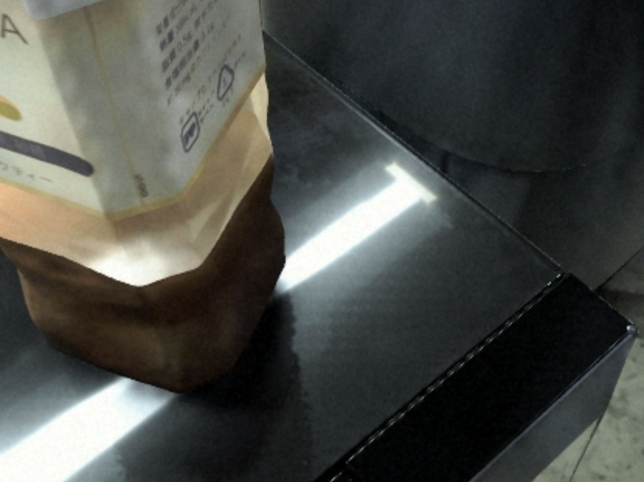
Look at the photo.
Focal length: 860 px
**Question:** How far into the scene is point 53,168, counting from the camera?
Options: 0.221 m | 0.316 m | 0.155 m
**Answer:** 0.155 m

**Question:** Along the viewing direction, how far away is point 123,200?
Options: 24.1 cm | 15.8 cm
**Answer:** 15.8 cm

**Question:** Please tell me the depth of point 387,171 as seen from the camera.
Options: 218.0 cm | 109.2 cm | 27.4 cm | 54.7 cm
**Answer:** 27.4 cm

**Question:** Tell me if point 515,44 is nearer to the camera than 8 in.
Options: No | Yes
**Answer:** No

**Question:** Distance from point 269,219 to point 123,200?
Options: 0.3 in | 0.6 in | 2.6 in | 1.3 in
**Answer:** 2.6 in

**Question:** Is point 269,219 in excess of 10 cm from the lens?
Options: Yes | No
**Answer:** Yes

